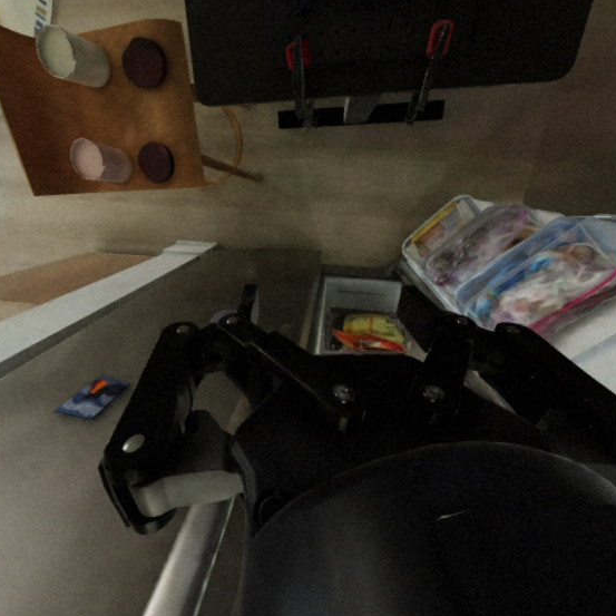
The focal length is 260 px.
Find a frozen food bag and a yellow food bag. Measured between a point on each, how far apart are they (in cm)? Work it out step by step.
Frozen food bag: at (365, 340), depth ≈ 91.7 cm
Yellow food bag: at (355, 324), depth ≈ 96.3 cm
Difference in the image plane ≈ 5.2 cm
Depth difference = 96.3 − 91.7 = 4.6 cm
Total distance = √(difference in the image plane² + depth difference²) = √(5.2² + 4.6²) = 6.9 cm
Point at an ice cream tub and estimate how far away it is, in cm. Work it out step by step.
Location: (90, 61)
Edge pixels: (61, 78), (81, 38)
Size in the image = √((81 − 61)² + (78 − 38)²) = 45 px
Real size ≈ 9.4 cm
Depth = focal length × real size / size in the image = 260 × 9.4 / 45 = 54.3 cm
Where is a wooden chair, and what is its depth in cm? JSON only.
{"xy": [119, 119], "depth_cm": 67.2}
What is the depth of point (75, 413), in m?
0.362
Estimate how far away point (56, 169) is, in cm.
68.3
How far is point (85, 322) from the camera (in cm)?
70.0
